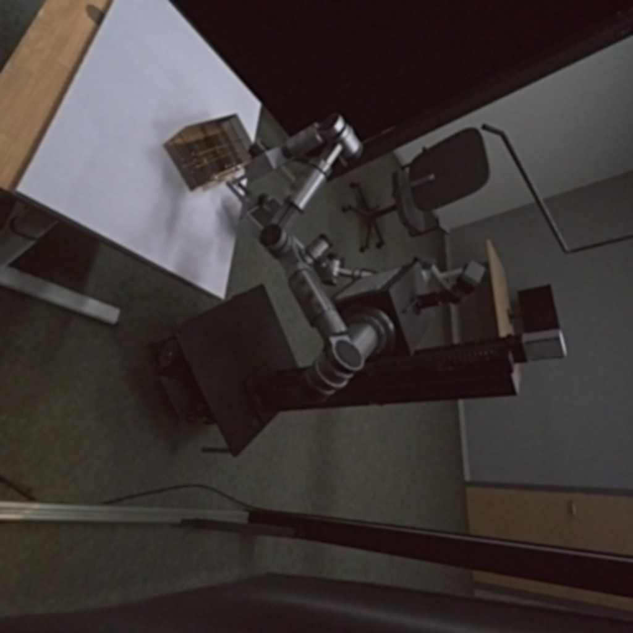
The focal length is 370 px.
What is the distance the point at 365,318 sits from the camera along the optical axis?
908 millimetres

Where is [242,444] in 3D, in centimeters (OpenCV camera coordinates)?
(-26.4, 45.8, 133.6)

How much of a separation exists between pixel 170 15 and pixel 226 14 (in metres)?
0.948

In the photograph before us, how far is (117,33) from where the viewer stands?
93.5 cm

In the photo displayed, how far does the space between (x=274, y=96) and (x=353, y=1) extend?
665 millimetres

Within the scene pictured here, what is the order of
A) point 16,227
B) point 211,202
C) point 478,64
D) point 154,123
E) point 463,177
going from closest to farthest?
1. point 16,227
2. point 154,123
3. point 211,202
4. point 478,64
5. point 463,177

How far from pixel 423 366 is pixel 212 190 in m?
0.788

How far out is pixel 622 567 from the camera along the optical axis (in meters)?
0.922

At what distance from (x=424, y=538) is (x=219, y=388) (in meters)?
0.834

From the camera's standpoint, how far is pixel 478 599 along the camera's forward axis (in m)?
1.098

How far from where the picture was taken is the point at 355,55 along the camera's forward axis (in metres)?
1.921

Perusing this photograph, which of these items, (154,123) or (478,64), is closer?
(154,123)

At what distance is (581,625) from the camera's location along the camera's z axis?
897mm

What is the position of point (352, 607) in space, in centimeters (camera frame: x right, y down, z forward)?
(10.1, 80.9, 104.2)

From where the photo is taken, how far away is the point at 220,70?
1.233 m

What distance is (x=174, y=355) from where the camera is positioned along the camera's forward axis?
1.392m

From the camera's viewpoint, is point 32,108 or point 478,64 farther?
point 478,64

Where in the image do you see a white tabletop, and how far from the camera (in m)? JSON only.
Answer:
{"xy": [99, 166], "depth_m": 0.829}

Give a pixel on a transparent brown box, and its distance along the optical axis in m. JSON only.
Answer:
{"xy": [202, 143], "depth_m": 0.956}
